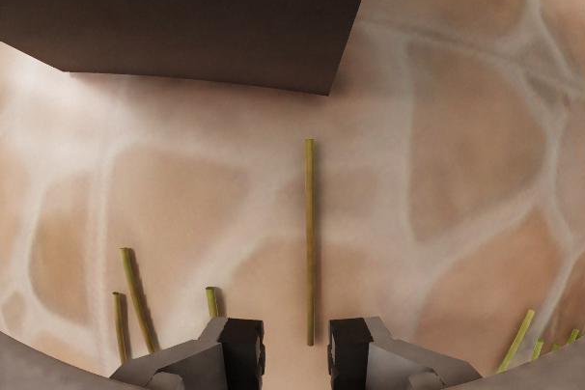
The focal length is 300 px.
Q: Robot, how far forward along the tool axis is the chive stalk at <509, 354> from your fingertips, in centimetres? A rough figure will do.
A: 3
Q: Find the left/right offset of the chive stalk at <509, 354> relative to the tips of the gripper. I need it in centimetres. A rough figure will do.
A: right 11
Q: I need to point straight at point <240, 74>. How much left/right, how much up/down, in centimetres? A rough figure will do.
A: left 2; up 9
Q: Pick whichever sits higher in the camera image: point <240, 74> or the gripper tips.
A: Point <240, 74>
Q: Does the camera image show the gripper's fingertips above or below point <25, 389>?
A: Above
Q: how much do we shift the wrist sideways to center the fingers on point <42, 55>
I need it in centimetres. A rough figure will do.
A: left 11
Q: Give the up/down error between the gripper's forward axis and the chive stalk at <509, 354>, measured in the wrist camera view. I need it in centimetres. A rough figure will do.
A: down 5
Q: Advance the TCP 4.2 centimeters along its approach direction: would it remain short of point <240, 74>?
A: No
